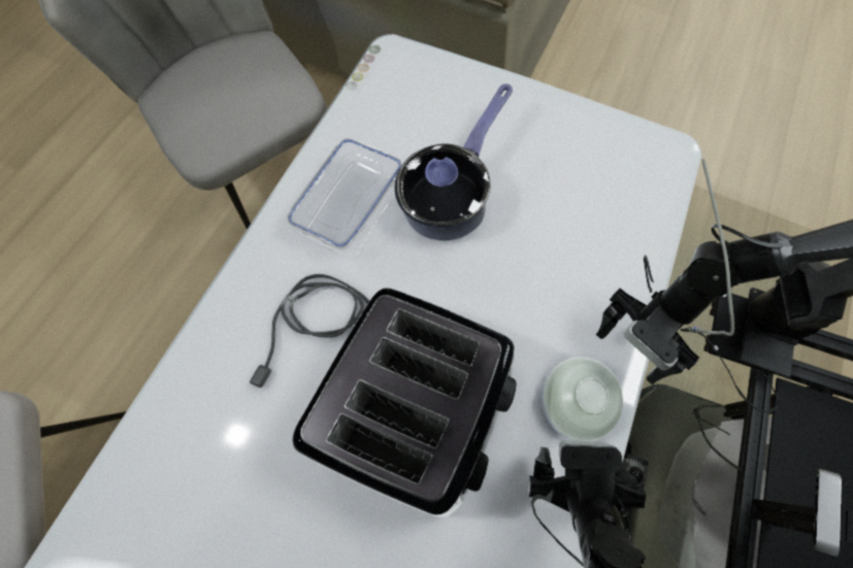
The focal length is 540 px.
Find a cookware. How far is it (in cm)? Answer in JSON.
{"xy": [459, 188], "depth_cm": 94.3}
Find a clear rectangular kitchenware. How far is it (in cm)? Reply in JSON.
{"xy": [353, 190], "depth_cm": 96.5}
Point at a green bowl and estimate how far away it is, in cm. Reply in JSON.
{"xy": [576, 389], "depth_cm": 83.0}
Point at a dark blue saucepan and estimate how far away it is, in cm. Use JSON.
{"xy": [418, 225], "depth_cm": 96.1}
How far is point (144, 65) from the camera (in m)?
1.442
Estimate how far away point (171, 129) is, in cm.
141.4
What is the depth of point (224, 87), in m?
1.477
